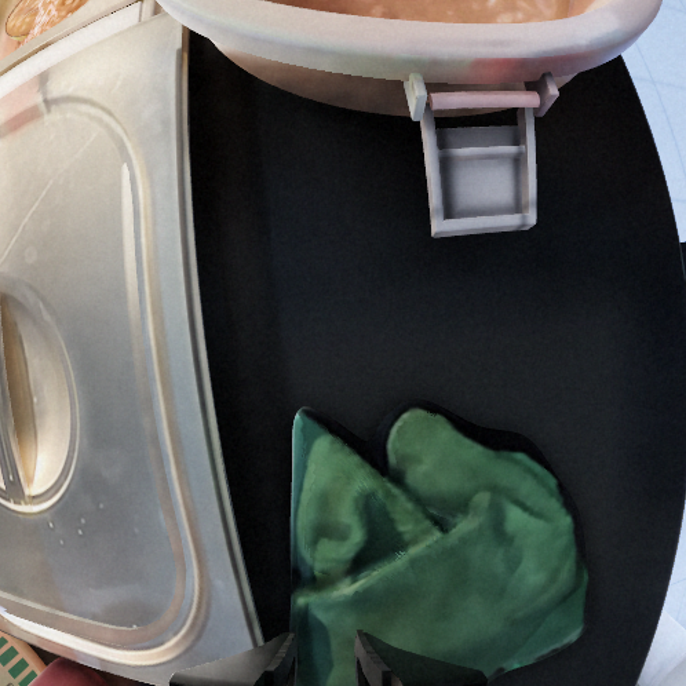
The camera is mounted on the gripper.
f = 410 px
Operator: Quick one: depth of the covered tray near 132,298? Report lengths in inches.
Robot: Around 5.9 inches.
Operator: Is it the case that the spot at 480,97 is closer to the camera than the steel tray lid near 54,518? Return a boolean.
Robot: true
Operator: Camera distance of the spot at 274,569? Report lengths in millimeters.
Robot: The camera is 168 millimeters from the spot at 274,569.
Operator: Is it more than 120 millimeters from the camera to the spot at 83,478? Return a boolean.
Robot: true
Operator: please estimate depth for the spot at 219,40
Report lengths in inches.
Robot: Somewhere near 4.0 inches.
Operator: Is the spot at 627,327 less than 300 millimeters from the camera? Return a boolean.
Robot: true
